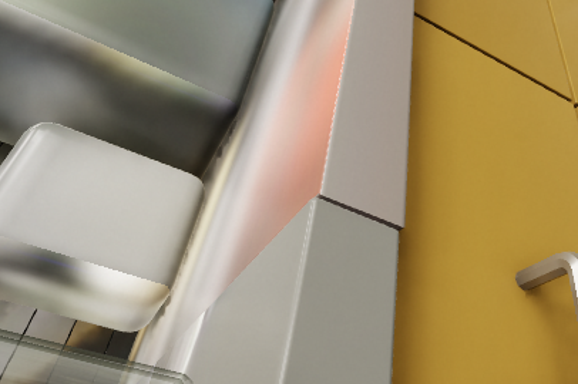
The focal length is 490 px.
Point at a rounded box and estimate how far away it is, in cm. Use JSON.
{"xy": [33, 231], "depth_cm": 42.8}
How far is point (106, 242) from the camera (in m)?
0.45
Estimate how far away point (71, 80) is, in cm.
55.8
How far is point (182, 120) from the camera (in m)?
0.59
